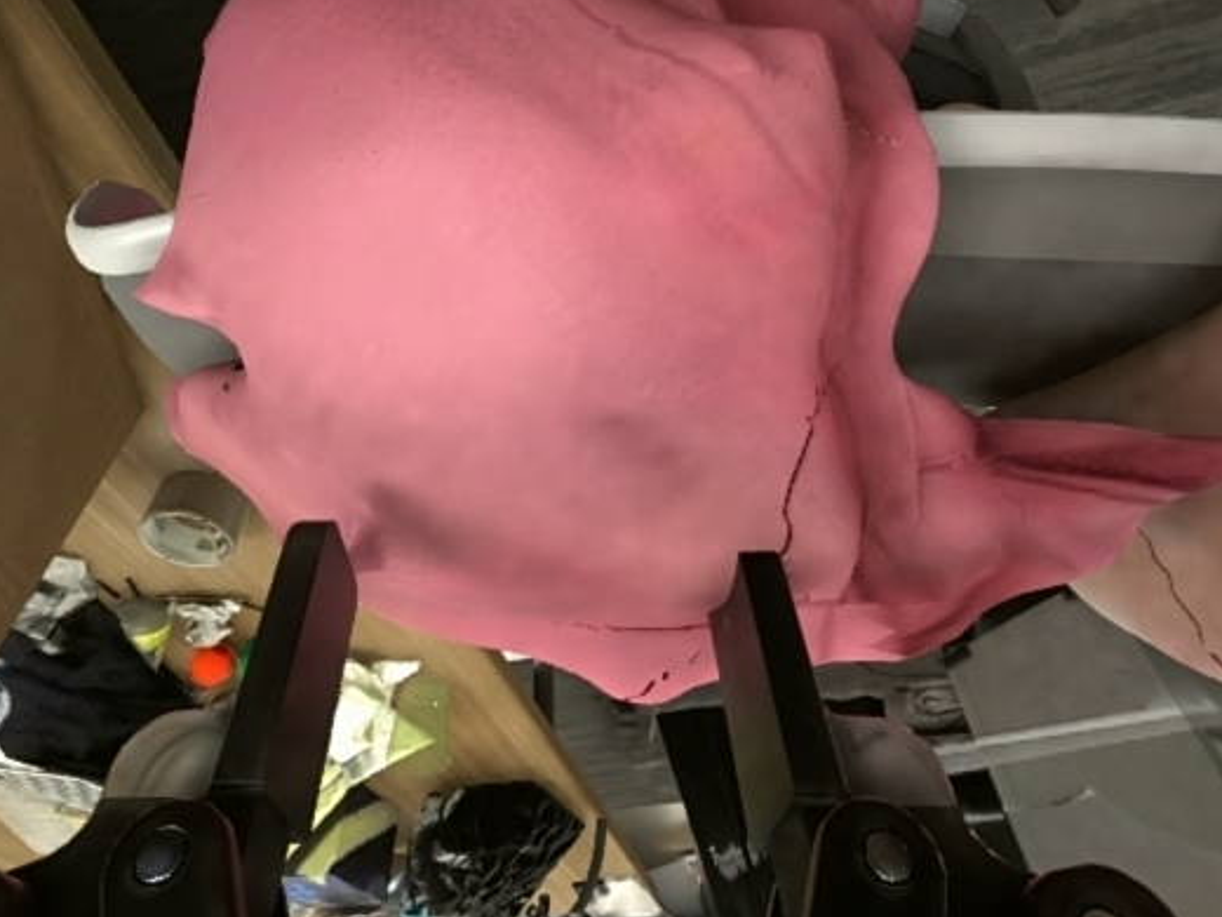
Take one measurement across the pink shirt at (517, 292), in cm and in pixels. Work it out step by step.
Actual span ≈ 14.9 cm
Edge pixels: (216, 469), (899, 69)
Apparent span = √((899 − 216)² + (469 − 69)²) = 792 px
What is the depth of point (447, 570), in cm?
12.7
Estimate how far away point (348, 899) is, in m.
1.111
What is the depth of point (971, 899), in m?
0.074
